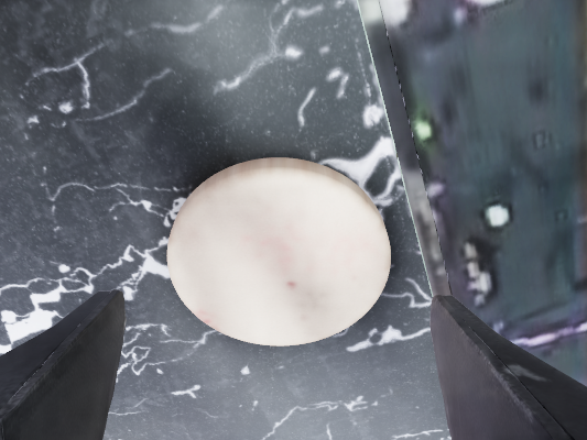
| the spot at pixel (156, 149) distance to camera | 6.9 inches |
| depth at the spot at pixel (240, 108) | 6.6 inches |
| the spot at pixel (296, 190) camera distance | 6.7 inches |
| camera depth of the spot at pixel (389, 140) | 6.9 inches |
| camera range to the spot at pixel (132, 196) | 7.3 inches |
